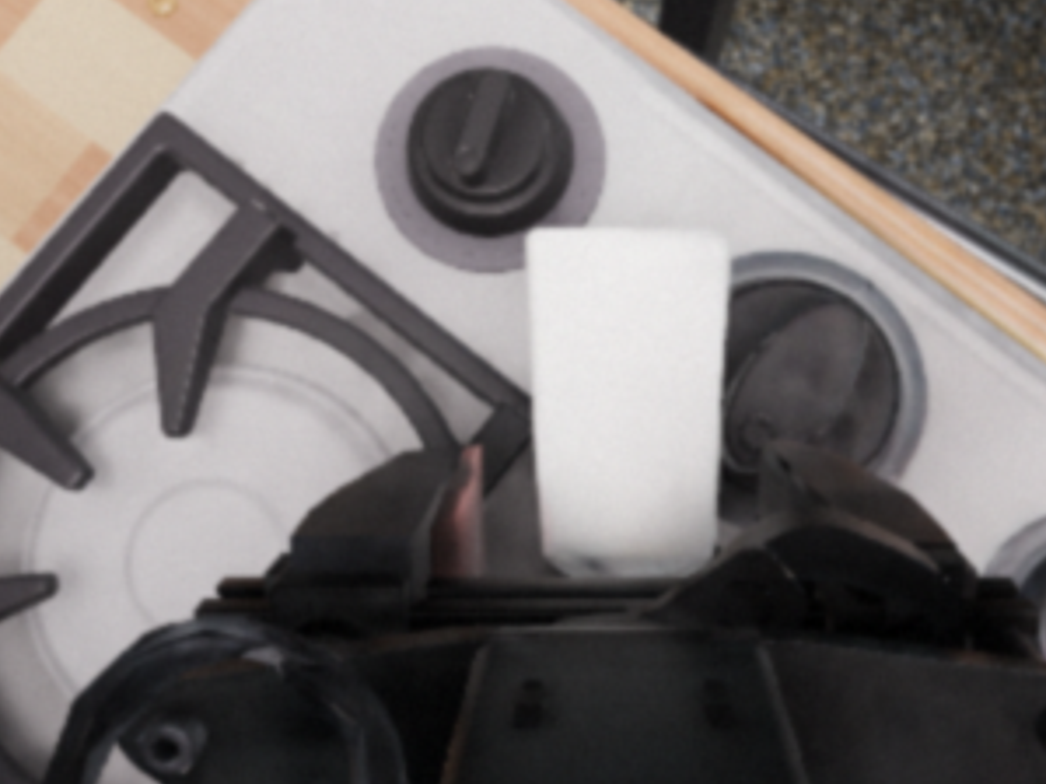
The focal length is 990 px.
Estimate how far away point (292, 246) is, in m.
0.20
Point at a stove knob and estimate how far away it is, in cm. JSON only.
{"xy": [484, 180], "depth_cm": 19.8}
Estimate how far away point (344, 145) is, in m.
0.21
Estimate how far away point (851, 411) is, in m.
0.20
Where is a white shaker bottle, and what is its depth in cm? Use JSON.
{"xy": [641, 383], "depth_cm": 16.6}
